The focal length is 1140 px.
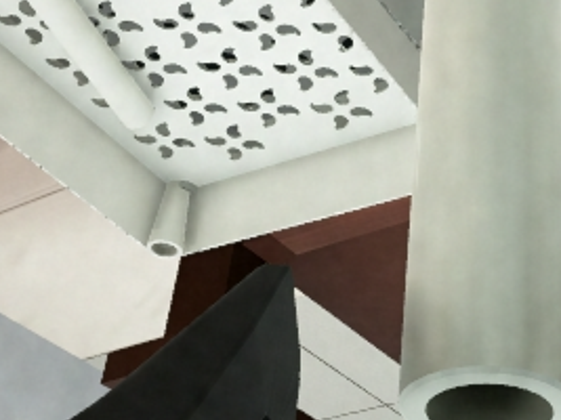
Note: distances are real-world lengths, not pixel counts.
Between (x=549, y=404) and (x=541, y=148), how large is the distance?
25 mm

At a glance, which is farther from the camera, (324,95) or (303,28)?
(324,95)

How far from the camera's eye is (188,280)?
98.2 cm

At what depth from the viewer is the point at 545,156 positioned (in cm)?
11.1

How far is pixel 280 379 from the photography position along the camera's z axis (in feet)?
0.357

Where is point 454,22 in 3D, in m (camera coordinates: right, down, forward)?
(0.019, -0.020, 0.121)

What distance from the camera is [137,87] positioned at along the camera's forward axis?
56.4 centimetres

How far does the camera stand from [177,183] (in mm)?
636

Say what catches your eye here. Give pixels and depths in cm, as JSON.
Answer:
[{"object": "white pole", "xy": [471, 131], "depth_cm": 11.2}, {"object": "stacked white trays", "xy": [272, 183], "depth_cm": 60.8}]

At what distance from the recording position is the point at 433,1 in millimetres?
127

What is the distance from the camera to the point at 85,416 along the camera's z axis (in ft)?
0.265

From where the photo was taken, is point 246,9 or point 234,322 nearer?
point 234,322

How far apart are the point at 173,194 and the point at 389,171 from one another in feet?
0.425

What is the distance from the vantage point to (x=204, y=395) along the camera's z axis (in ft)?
0.274

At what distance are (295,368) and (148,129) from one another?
49.3cm

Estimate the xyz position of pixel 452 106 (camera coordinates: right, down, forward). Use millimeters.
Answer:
(17, -10, 115)

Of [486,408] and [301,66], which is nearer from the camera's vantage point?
[486,408]

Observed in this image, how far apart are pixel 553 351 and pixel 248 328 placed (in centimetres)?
2.7
